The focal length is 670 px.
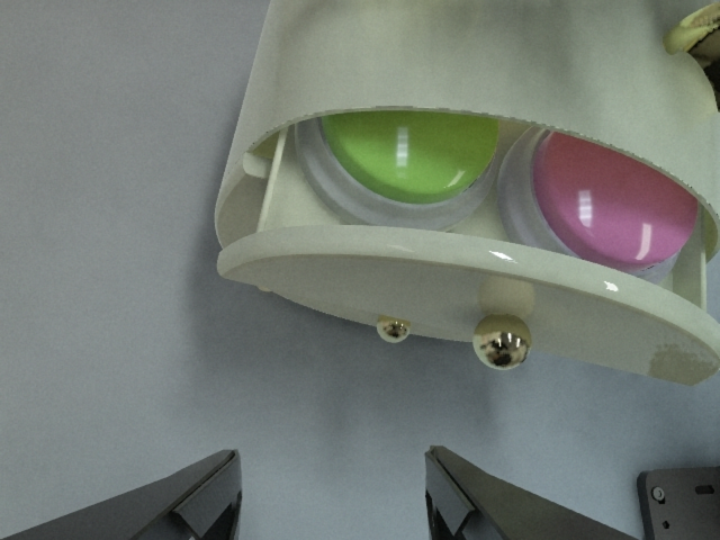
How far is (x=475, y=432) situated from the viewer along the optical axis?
17.49 inches

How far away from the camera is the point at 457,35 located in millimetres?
230

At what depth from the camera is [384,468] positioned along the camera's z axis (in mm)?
423

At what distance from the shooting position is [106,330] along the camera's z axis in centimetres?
40.9

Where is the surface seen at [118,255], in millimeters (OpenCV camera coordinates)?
(-152, -9, 424)

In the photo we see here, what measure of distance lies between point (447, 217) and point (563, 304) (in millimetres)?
67

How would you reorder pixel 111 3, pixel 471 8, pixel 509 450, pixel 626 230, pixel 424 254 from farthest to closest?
pixel 111 3
pixel 509 450
pixel 626 230
pixel 471 8
pixel 424 254

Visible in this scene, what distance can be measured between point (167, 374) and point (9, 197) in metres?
0.149

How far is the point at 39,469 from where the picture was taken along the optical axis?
37.7 centimetres

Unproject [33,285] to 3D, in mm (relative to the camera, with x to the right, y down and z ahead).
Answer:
(-197, 9, 407)

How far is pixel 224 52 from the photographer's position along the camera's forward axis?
19.19 inches

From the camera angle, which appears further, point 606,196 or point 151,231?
point 151,231

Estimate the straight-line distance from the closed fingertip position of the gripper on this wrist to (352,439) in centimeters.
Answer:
25.5

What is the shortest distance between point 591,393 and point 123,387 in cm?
31.2

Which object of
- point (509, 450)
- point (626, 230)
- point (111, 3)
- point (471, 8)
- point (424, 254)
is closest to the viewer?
point (424, 254)

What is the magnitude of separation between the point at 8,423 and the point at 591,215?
330 mm

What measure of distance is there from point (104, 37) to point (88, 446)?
27.6cm

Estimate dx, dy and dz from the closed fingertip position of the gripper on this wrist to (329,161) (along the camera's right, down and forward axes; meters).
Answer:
(-0.006, -0.095, 0.081)

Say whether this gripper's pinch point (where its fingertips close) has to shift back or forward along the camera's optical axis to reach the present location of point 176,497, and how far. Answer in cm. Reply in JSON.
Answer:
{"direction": "back", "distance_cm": 5.1}

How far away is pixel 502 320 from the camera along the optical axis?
0.760 feet

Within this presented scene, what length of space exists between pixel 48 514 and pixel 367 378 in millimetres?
199

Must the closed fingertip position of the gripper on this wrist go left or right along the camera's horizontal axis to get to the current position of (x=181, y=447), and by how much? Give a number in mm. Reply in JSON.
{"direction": "left", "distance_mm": 100}

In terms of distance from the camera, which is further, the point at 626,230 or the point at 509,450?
the point at 509,450

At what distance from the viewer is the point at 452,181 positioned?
0.252 m

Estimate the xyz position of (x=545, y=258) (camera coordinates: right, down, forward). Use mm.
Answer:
(56, -4, 203)

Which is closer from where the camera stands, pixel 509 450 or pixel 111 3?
pixel 509 450

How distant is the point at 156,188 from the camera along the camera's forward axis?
0.444 metres
